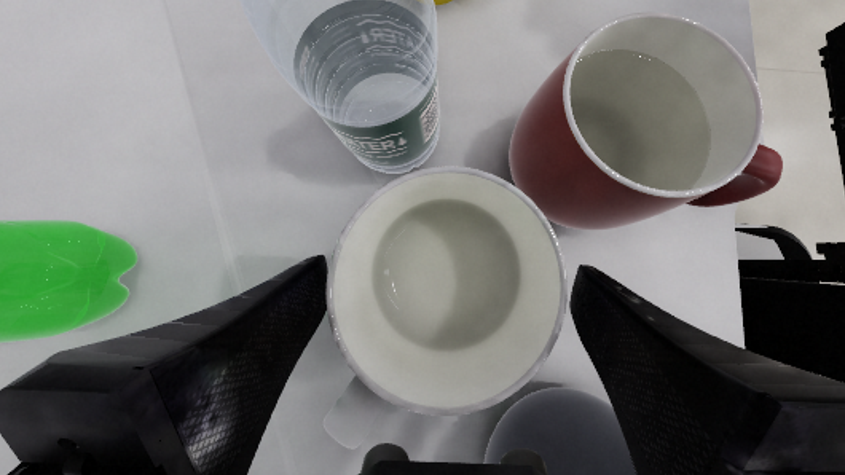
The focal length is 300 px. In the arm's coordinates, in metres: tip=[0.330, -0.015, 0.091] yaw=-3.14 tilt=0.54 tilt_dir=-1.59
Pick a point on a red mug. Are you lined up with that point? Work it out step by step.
Red mug: pixel (627, 107)
Spot straight below the gripper: (448, 272)
Gap right in the picture ≈ 0.082 m
Gap up in the picture ≈ 0.083 m
Picture right, in the arm's axes = (cos(yaw), sin(yaw)) = (cos(-3.14), sin(-3.14)) = (-1.000, -0.002)
Picture up, in the arm's axes = (-sin(yaw), cos(yaw)) = (0.002, -1.000)
Move = gap right × picture right + gap up × picture up = 0.082 × (-1.000, -0.002) + 0.083 × (0.002, -1.000) = (-0.082, -0.083) m
New position = tip + move = (0.330, -0.015) + (-0.082, -0.083) = (0.248, -0.098) m
Length of the move = √((-0.082)² + (-0.083)²) = 0.117 m
Lined up (within 0.02 m)? 0.117 ≥ 0.02, so no
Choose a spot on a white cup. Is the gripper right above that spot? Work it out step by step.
White cup: pixel (442, 246)
Spot straight below the gripper: (448, 272)
Gap right in the picture ≈ -0.004 m
Gap up in the picture ≈ 0.015 m
Picture right, in the arm's axes = (cos(yaw), sin(yaw)) = (cos(-3.14), sin(-3.14)) = (-1.000, -0.002)
Picture up, in the arm's axes = (-sin(yaw), cos(yaw)) = (0.002, -1.000)
Move = gap right × picture right + gap up × picture up = -0.004 × (-1.000, -0.002) + 0.015 × (0.002, -1.000) = (0.004, -0.015) m
New position = tip + move = (0.330, -0.015) + (0.004, -0.015) = (0.334, -0.030) m
Length of the move = √(0.004² + (-0.015)²) = 0.016 m
Lined up (within 0.02 m)? 0.016 < 0.02, so yes
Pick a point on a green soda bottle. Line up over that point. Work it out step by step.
Green soda bottle: pixel (39, 286)
Spot straight below the gripper: (448, 272)
Gap right in the picture ≈ -0.188 m
Gap up in the picture ≈ -0.012 m
Picture right, in the arm's axes = (cos(yaw), sin(yaw)) = (cos(-3.14), sin(-3.14)) = (-1.000, -0.002)
Picture up, in the arm's axes = (-sin(yaw), cos(yaw)) = (0.002, -1.000)
Move = gap right × picture right + gap up × picture up = -0.188 × (-1.000, -0.002) + (-0.012) × (0.002, -1.000) = (0.188, 0.012) m
New position = tip + move = (0.330, -0.015) + (0.188, 0.012) = (0.518, -0.003) m
Length of the move = √(0.188² + 0.012²) = 0.188 m
Already lined up (within 0.02 m)? 0.188 ≥ 0.02, so no
